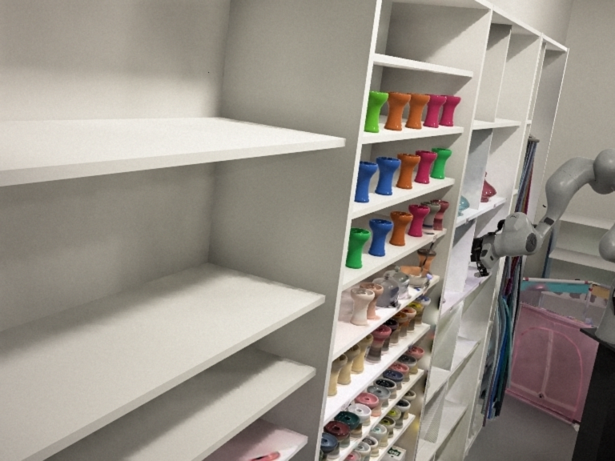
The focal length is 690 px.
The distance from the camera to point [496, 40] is 235 centimeters.
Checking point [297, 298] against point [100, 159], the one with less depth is point [100, 159].
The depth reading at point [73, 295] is 113 centimeters.
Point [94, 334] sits 104 centimeters from the camera.
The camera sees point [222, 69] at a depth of 137 centimeters.
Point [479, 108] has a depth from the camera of 241 centimeters.
